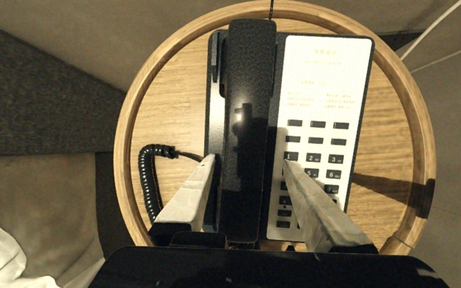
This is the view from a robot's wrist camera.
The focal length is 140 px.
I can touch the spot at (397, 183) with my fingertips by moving 19.2 cm to the right, 6.1 cm down and 4.3 cm forward.
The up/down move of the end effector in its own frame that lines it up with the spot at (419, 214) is 8.5 cm down.
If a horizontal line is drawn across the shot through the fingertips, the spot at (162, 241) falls below it.
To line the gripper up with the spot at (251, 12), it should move 0.1 cm to the right and 12.5 cm up.
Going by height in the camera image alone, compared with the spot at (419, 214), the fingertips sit higher.
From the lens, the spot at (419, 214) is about 16.9 cm away.
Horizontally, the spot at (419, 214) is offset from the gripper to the right.
